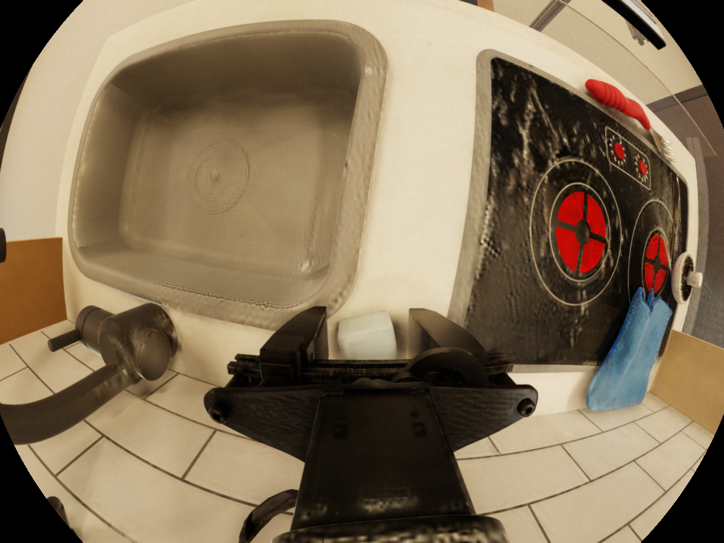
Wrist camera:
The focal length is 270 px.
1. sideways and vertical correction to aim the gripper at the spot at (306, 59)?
left by 40 mm / up by 164 mm
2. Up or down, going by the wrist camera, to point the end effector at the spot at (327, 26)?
up
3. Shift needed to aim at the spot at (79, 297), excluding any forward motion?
left by 240 mm / up by 6 mm
